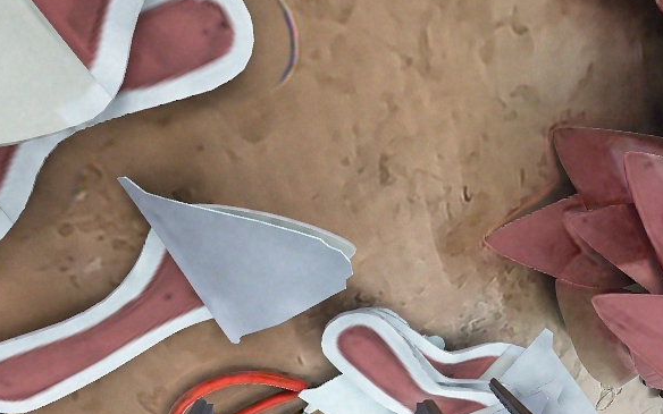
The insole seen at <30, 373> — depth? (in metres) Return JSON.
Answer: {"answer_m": 0.234}
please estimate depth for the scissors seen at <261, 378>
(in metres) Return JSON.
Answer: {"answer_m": 0.300}
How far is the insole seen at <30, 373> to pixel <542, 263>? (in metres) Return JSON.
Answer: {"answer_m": 0.368}
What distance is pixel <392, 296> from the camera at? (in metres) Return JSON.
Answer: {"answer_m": 0.328}
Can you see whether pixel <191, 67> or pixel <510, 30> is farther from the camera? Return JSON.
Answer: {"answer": "pixel <510, 30>"}
